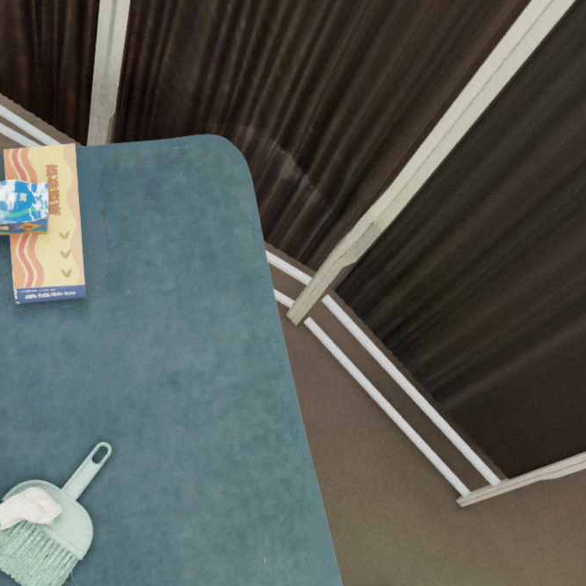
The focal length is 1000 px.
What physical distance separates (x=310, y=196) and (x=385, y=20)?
1.613ft

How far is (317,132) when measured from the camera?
4.996 feet

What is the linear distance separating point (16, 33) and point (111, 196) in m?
0.524

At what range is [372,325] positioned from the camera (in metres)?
1.894

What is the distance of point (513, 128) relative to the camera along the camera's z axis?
127.1cm

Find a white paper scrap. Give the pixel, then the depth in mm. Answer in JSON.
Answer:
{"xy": [15, 511], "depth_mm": 1160}

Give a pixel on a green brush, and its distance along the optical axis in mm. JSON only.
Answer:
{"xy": [75, 517], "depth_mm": 1193}

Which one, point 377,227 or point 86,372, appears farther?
point 377,227

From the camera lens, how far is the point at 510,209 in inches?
54.16

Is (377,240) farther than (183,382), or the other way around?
(377,240)

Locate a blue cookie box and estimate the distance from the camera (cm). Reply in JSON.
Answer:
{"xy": [17, 205], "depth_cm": 121.4}

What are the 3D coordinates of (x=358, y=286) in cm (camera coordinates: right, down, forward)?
(12.0, -1.1, 184.3)

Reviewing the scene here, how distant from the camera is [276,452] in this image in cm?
128.8

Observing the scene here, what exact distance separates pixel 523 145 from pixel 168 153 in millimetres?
482

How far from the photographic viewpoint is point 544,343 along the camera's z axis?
152.0cm

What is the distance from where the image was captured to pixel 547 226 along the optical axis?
134.3cm

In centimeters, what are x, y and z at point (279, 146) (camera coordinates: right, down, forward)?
(-2.3, -23.7, 160.9)

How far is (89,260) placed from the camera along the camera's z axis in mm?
1314

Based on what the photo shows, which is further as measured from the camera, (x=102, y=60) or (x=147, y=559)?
(x=102, y=60)

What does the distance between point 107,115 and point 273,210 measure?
13.64 inches
